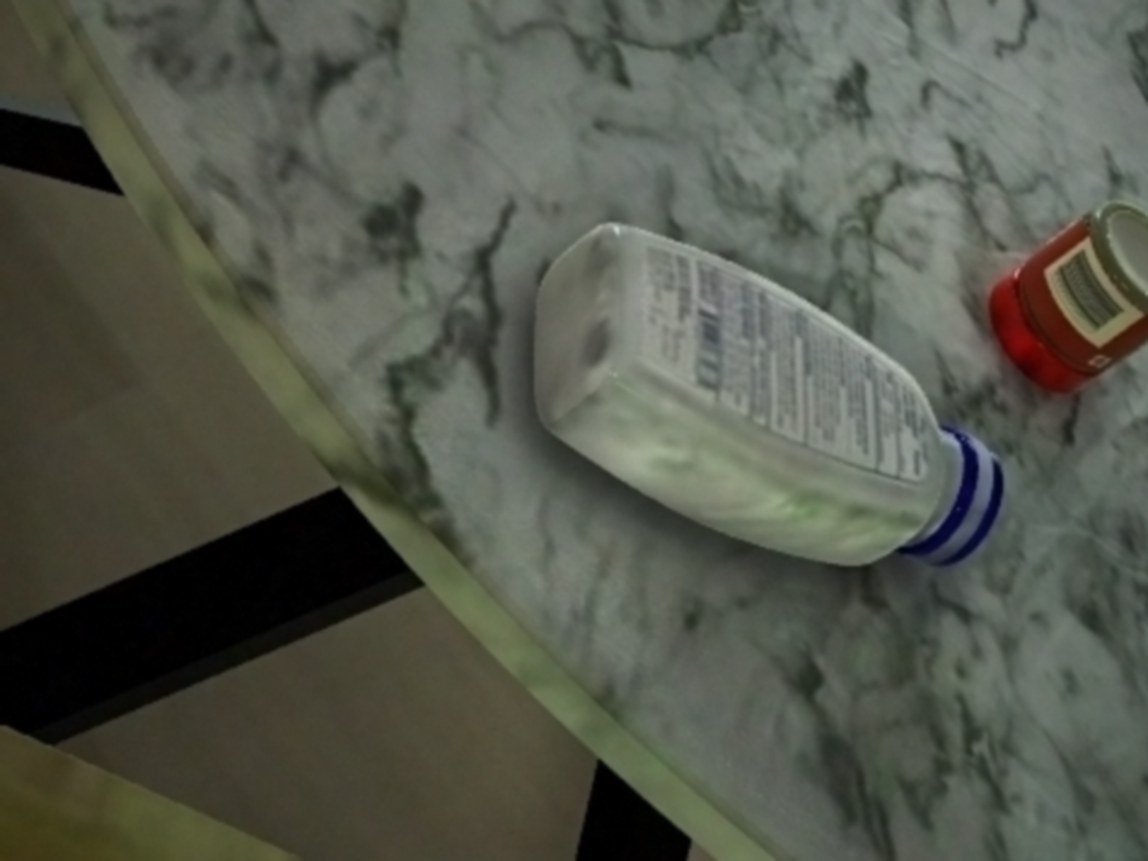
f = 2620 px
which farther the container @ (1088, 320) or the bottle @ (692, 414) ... container
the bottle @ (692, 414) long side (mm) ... 129
